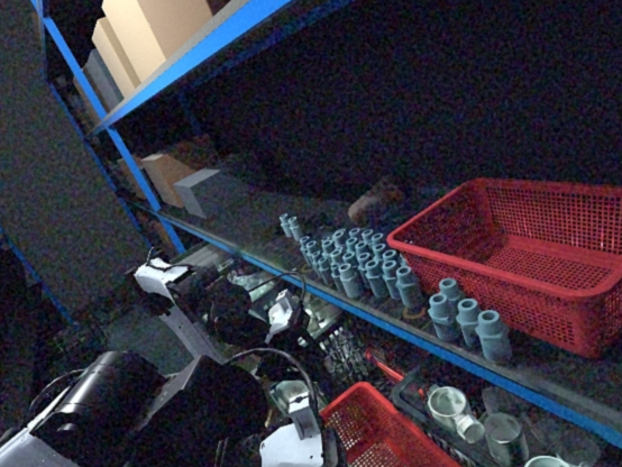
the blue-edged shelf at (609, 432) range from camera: 0.43 m
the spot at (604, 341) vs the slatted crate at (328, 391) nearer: the spot at (604, 341)
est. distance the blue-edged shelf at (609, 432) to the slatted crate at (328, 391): 0.72 m
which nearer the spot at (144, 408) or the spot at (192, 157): the spot at (144, 408)
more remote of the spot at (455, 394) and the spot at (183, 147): the spot at (183, 147)
